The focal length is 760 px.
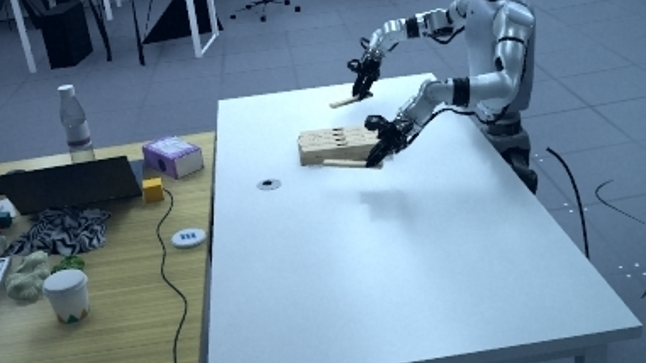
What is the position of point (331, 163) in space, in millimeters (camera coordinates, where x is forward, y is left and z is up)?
(1737, -20, 41)

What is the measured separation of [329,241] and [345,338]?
323 millimetres

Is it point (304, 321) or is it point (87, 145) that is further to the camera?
point (87, 145)

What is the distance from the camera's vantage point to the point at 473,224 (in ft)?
5.092

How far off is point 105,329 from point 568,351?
0.799 m

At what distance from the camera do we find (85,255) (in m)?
1.602

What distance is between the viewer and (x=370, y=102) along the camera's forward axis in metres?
2.273

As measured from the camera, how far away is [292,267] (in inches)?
58.04

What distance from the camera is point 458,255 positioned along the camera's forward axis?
145.3 centimetres

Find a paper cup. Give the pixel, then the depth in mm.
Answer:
[70, 282], 1348 mm

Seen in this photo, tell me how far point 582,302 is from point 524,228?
0.268 metres

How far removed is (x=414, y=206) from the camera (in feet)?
5.416

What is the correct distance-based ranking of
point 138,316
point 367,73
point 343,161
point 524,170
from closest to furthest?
point 138,316 → point 343,161 → point 524,170 → point 367,73

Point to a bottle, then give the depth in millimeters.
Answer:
(78,139), 1981 millimeters

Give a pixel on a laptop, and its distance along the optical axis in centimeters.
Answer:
[82,187], 173.8 centimeters

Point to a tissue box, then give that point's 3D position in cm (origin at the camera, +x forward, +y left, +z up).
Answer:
[155,160], at (193.9, 42.9, 5.4)

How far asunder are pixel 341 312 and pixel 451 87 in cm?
56.8

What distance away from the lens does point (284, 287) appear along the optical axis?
141.3 centimetres

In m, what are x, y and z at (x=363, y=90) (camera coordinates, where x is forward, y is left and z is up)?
(2.173, -0.117, 0.261)

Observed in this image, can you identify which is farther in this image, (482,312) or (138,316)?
(138,316)

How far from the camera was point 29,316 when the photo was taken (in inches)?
55.67
